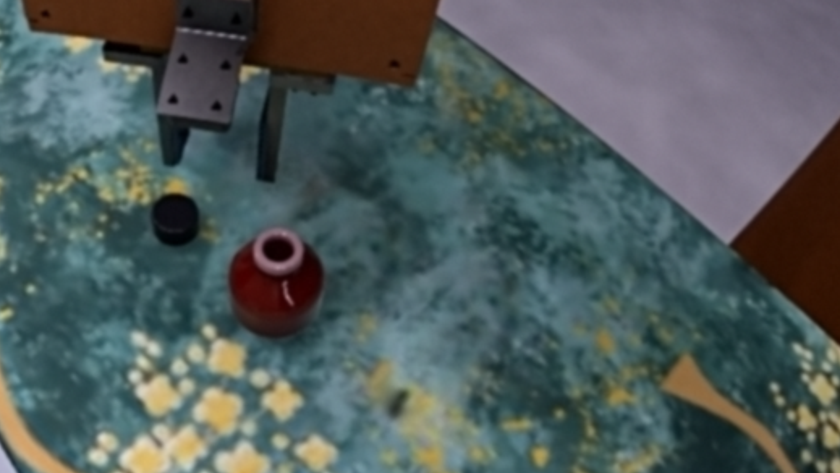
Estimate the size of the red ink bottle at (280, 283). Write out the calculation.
True span ≈ 4.5 cm
Endpoints: (228, 283), (325, 283)
Span in pixels = 325 - 228 = 97 px
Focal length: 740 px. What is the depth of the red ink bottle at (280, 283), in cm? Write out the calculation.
Distance = focal length × true span / span in pixels = 740 × 4.5 / 97 = 34.3 cm
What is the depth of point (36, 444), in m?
0.306
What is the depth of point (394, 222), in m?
0.402
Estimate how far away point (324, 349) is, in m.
0.354
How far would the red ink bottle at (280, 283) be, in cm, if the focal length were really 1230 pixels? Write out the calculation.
Distance = focal length × true span / span in pixels = 1230 × 4.5 / 97 = 57.1 cm
